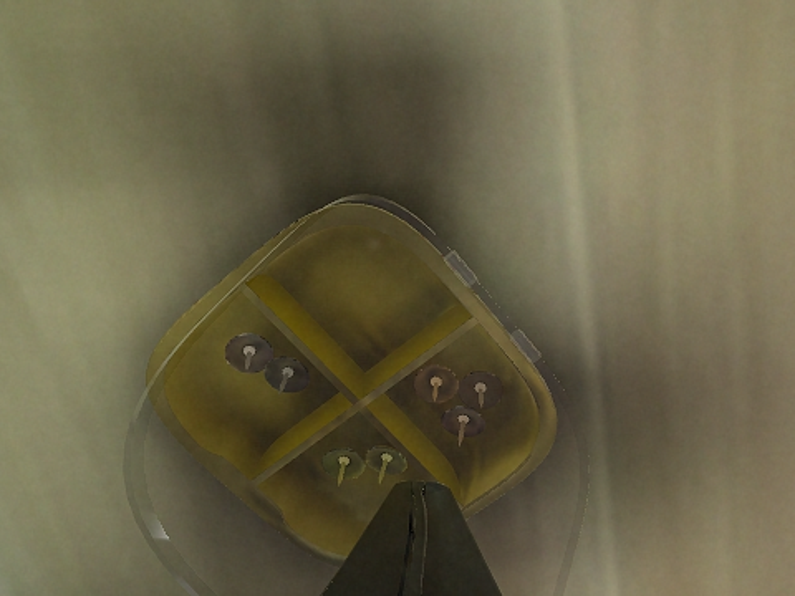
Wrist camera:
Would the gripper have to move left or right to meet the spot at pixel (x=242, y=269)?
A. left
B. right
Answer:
A
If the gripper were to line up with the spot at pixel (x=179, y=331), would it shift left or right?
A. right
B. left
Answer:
B
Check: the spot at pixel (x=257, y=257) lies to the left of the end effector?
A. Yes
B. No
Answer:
A
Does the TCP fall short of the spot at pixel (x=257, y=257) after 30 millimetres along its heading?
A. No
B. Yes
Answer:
B
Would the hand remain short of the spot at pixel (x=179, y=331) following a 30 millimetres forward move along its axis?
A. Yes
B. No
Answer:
A
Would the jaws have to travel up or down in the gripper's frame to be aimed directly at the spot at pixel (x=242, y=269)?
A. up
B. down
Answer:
A
